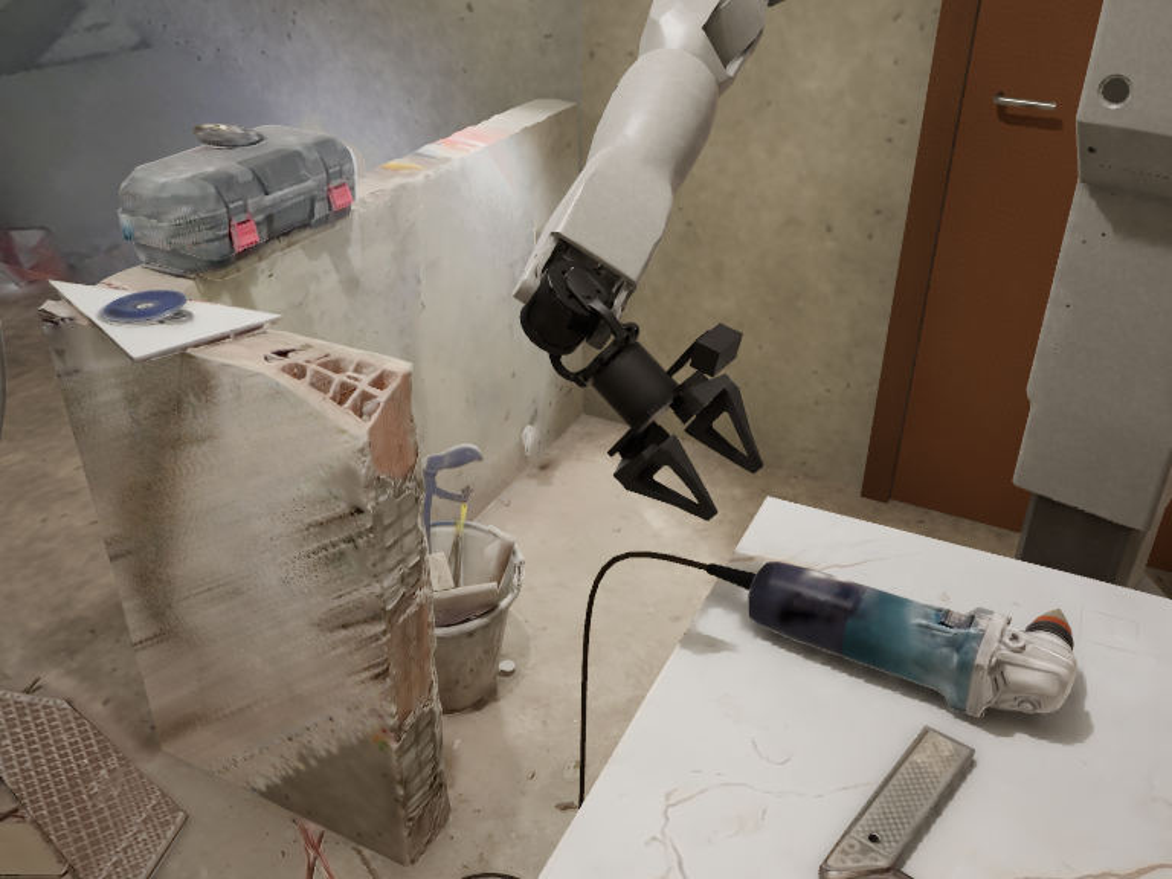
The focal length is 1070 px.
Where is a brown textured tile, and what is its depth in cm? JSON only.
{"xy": [57, 777], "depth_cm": 191.2}
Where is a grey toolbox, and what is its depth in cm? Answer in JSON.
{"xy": [226, 214], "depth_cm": 158.2}
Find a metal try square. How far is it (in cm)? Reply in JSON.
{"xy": [879, 826], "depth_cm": 76.7}
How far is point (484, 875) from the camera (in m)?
1.748
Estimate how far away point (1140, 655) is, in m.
0.936
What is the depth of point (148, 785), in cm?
190.2
